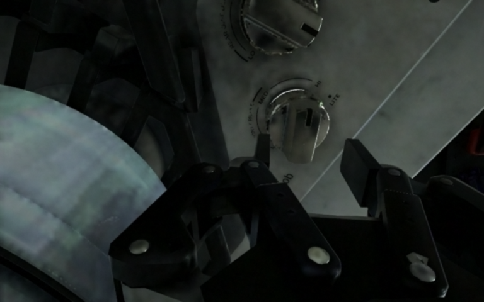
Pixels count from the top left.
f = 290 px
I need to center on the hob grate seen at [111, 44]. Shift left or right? Left, judging by the image.
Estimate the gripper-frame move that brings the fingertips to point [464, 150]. 0.280 m to the right, 0.114 m down and 0.253 m forward to reach point [464, 150].
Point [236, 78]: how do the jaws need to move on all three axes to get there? 0.044 m to the left, 0.032 m up and 0.039 m forward from the fingertips.
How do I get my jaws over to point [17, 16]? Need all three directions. Roughly 0.177 m to the left, 0.070 m up and 0.033 m forward.
